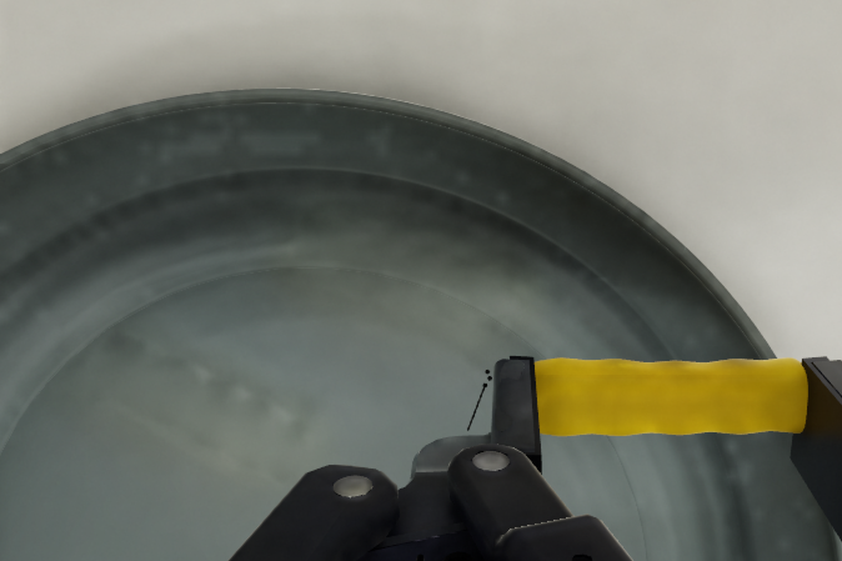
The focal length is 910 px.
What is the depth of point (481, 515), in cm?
11.2
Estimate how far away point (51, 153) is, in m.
0.191
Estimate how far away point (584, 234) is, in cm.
20.5
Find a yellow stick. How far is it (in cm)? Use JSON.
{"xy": [658, 386], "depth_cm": 16.4}
